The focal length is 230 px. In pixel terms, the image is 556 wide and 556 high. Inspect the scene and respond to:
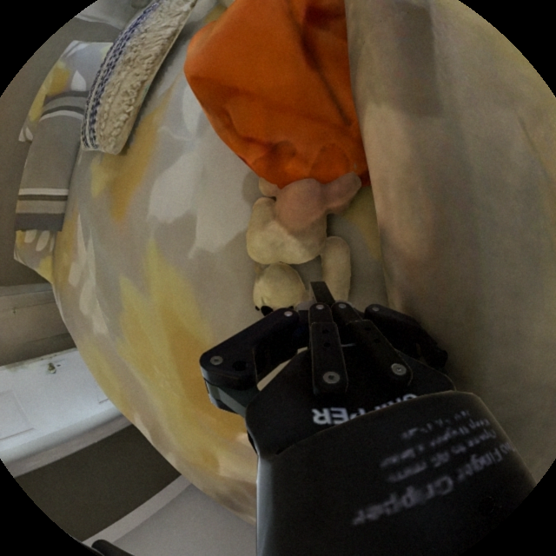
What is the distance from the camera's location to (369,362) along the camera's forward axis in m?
0.08

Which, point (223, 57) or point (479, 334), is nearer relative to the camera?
point (479, 334)

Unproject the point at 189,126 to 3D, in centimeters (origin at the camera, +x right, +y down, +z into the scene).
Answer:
(-13.9, -23.9, 28.7)

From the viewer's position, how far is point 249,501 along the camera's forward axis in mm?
297

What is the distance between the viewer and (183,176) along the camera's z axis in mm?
294

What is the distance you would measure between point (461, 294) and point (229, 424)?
337 millimetres

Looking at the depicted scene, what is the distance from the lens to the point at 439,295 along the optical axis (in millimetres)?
82

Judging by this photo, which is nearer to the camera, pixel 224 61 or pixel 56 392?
pixel 224 61

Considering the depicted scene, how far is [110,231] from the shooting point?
395mm

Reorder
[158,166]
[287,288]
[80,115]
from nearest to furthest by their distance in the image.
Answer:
[287,288], [158,166], [80,115]

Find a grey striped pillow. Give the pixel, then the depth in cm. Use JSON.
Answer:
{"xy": [37, 214], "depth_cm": 49.2}

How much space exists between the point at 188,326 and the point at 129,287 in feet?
0.55

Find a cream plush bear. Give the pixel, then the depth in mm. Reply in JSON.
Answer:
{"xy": [300, 235], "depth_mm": 197}

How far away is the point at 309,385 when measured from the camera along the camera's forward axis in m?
0.07

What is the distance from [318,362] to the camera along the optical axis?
7.7 cm

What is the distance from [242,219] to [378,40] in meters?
0.23

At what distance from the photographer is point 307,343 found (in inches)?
4.73

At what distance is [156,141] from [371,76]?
0.38m

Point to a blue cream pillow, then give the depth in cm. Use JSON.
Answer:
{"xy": [120, 111], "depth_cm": 29.0}

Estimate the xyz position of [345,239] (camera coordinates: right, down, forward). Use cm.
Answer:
(6.7, -3.9, 22.0)
